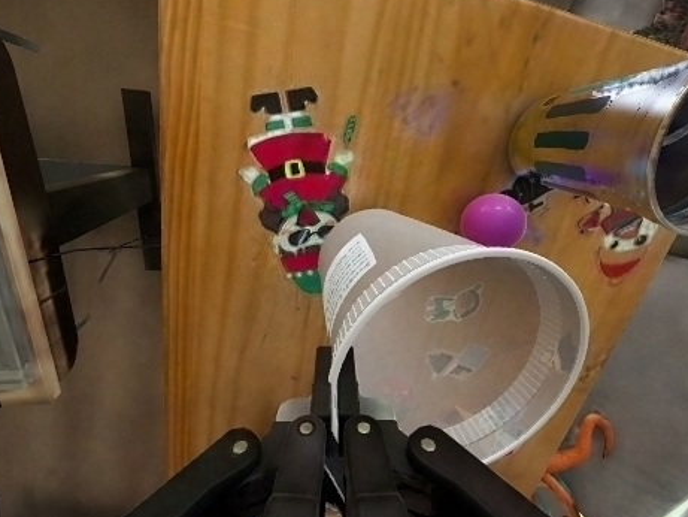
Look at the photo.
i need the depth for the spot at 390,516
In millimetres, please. Estimated at 69 mm.
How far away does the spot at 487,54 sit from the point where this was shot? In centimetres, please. Its depth is about 23.2 cm.
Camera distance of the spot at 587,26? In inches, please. Looks like 9.4 in.
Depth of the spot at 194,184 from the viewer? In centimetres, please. Roughly 22.5 cm.
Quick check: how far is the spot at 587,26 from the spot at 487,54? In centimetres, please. About 8.4 cm apart.
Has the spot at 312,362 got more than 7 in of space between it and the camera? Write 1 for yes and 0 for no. 1
